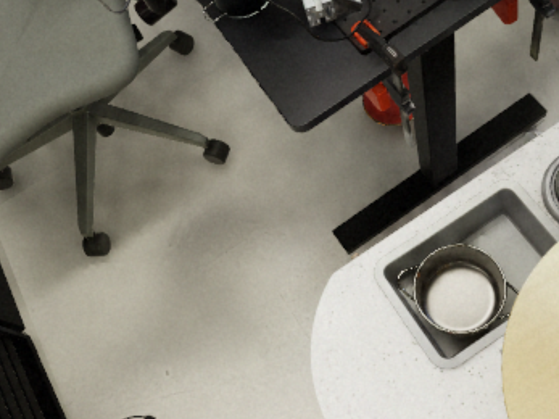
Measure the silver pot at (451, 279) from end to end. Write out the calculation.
Real size ≈ 13.2 cm
Edges: (431, 251), (486, 328)
Apparent size = √((486 − 431)² + (328 − 251)²) = 95 px
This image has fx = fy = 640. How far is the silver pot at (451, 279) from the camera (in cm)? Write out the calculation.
Depth = focal length × real size / apparent size = 640 × 13.2 / 95 = 88.9 cm
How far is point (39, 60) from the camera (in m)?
1.301
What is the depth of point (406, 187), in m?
1.551
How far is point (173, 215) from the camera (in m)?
1.677
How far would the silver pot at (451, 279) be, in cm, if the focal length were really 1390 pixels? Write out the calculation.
Depth = focal length × real size / apparent size = 1390 × 13.2 / 95 = 193.1 cm
